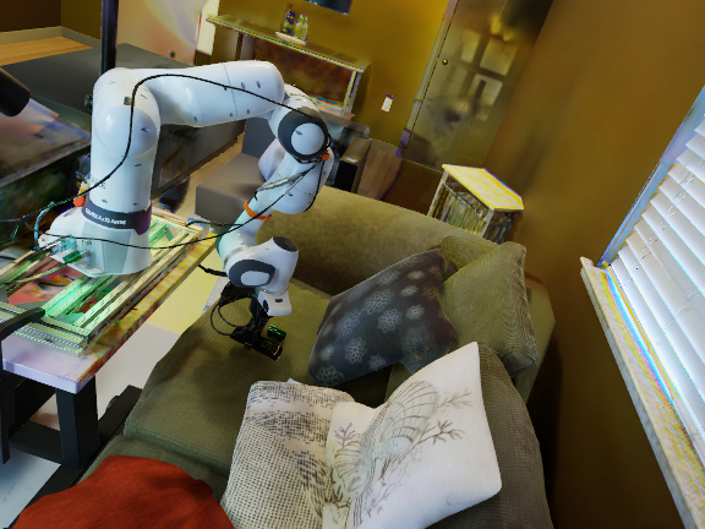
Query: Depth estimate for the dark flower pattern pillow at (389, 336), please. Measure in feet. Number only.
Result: 4.7
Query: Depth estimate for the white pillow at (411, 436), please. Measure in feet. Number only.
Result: 3.1
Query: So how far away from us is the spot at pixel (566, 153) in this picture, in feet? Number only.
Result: 7.7
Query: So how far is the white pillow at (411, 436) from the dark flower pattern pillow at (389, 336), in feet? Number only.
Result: 1.6
